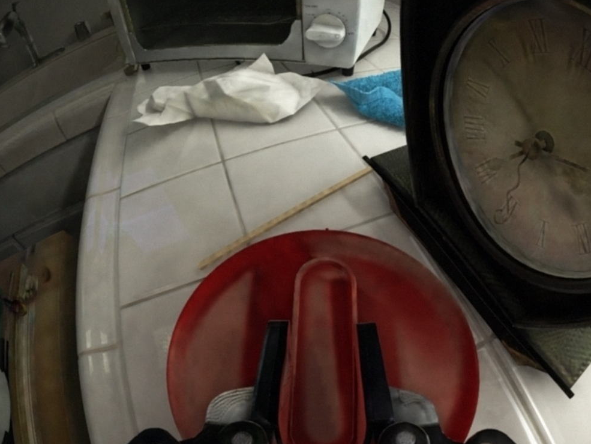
Query: For my depth test, please say which of pixel <566, 21> and the white crumpled paper towel at pixel <249, 99> is the farther object.
Result: The white crumpled paper towel at pixel <249, 99>
Query: Compared with pixel <399, 56>, is the thin wooden skewer at pixel <350, 181> farther from the camera? Yes or no?
Result: No
Query: From the camera, how far is pixel <425, 367>?
Result: Roughly 10.3 cm
Query: Please report the distance between the lens and pixel <526, 270>.
Result: Roughly 12.7 cm
Query: How far into the scene is pixel <149, 120>, counting from the camera?
Result: Roughly 27.4 cm
Query: Estimate how far from the lens pixel <228, 264> is.
Result: Roughly 13.5 cm
